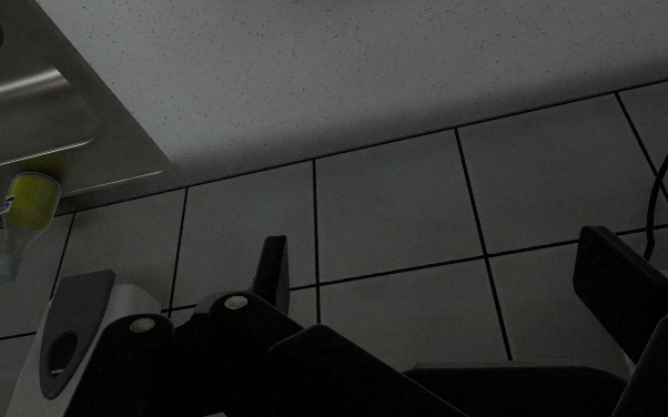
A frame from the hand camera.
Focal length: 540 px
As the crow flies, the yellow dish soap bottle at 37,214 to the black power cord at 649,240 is 29.1 in.
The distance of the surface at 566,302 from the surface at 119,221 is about 24.5 in.
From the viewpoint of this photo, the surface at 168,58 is 24.2 in away.
